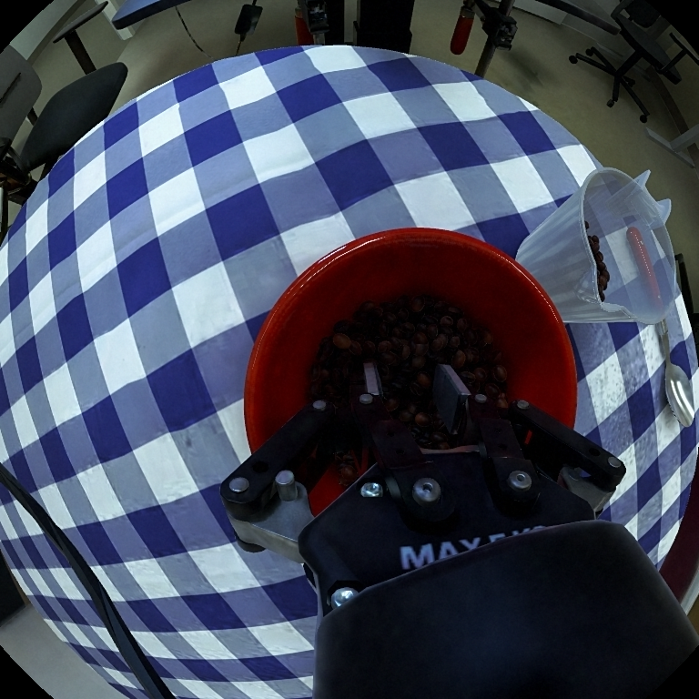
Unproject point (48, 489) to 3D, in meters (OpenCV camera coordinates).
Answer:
(-0.283, 0.131, 0.179)

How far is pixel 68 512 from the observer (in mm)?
179

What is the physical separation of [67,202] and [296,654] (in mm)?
453

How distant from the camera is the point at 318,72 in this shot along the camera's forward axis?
19.0 centimetres

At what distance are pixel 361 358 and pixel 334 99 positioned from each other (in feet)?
0.65

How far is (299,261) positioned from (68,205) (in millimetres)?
239

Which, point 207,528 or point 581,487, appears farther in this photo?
point 207,528

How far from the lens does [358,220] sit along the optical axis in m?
0.19

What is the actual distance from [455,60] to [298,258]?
1587 millimetres

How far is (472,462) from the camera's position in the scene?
0.09m

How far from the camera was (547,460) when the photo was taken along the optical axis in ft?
0.33

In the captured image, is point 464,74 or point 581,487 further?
point 464,74

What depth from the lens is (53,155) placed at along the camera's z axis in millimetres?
537

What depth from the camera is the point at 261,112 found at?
18.9 cm

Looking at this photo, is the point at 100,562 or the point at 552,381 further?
the point at 100,562

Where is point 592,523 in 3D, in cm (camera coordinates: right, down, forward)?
(4.0, 2.9, 3.5)

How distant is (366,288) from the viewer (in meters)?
0.16
